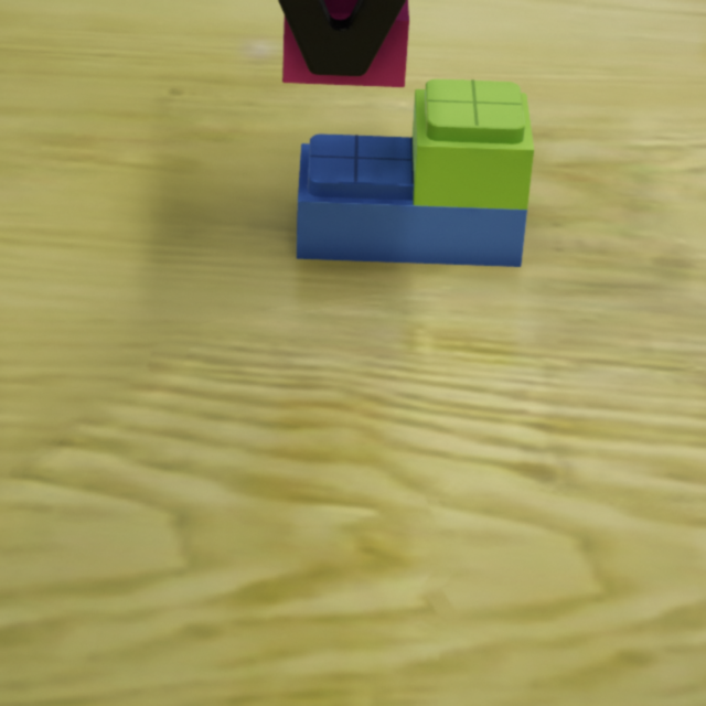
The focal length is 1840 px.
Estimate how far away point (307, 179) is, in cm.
51.7
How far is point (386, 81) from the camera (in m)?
0.476
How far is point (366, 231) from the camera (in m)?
0.513
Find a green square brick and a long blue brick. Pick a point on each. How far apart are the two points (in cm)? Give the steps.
Green square brick: pixel (449, 151), depth ~ 49.8 cm
Long blue brick: pixel (346, 217), depth ~ 51.1 cm
Gap in the image plane ~ 3.3 cm
Depth gap = 51.1 - 49.8 = 1.3 cm
Distance = sqrt(gap in the image plane**2 + depth gap**2) = sqrt(3.3**2 + 1.3**2) = 3.5 cm
